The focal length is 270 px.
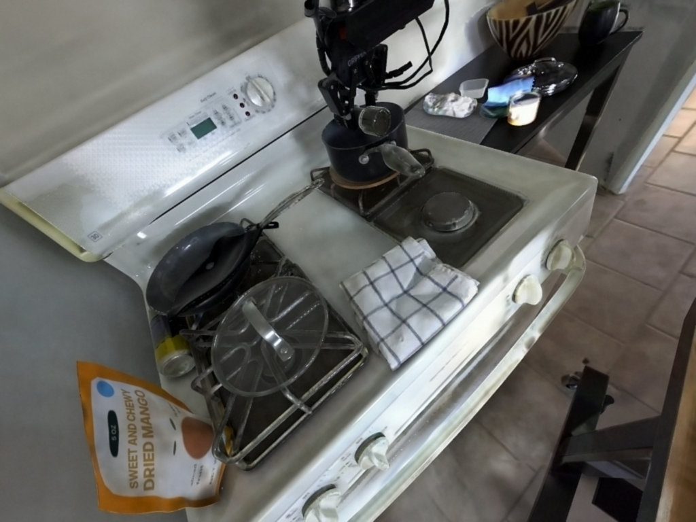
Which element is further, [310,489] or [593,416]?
[593,416]

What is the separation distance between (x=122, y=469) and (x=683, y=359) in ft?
2.605

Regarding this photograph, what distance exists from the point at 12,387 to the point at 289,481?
0.324m

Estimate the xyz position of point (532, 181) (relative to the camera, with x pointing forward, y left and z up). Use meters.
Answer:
(0.489, -0.336, 0.145)

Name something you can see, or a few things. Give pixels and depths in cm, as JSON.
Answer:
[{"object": "frying pan", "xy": [179, 272], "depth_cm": 54.4}, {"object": "white checkered towel", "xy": [405, 282], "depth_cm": 40.8}, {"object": "small glass jar", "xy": [370, 116], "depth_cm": 47.1}]

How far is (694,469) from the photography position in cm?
35.0

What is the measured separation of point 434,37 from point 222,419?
136.3 cm

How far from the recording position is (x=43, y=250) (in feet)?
1.602

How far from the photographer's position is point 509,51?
1.053m

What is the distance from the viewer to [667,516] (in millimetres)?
339

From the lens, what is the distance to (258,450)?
0.354 metres

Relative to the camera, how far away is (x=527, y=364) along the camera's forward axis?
1.095m

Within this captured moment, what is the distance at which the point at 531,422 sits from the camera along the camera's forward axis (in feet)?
3.235

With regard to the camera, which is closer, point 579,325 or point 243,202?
point 243,202

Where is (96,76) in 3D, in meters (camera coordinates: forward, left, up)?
(0.567, 0.530, 0.389)

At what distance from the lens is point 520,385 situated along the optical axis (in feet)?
3.479

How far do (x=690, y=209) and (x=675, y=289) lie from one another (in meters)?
0.489

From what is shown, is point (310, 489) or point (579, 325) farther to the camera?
point (579, 325)
